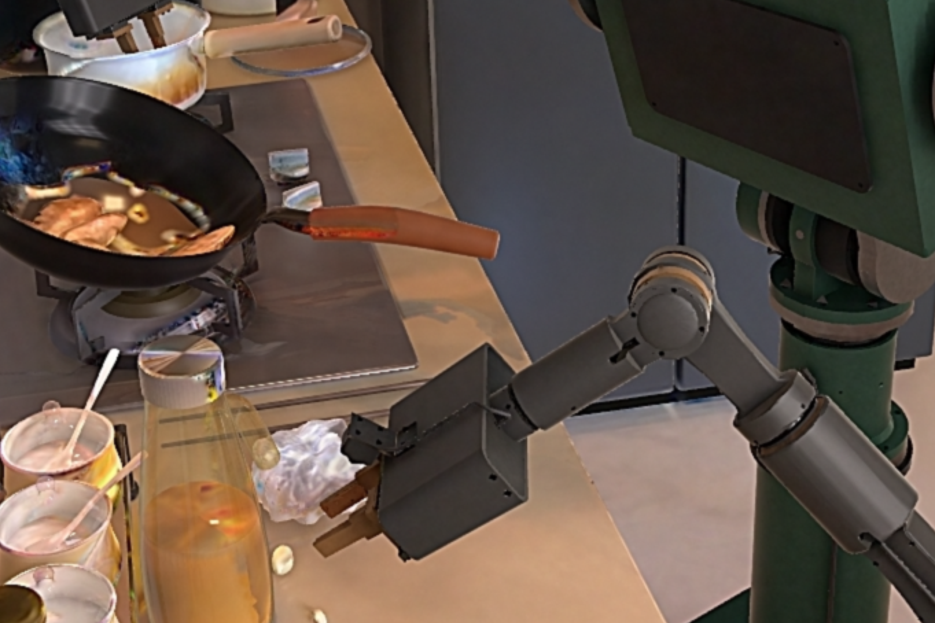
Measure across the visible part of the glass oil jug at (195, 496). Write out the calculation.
True size ~ 7.7 cm
Edges: (138, 497), (258, 496)
Apparent size = sqrt((258 - 138)**2 + (497 - 496)**2) = 120 px
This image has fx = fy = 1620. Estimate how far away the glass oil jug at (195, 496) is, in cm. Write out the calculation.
Distance from the camera = focal length * true size / apparent size = 1620 * 7.7 / 120 = 104.0 cm
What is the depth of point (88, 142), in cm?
157.5
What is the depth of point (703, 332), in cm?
102.8
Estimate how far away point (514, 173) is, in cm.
250.4
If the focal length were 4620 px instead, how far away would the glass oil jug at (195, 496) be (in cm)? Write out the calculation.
Distance from the camera = focal length * true size / apparent size = 4620 * 7.7 / 120 = 296.4 cm
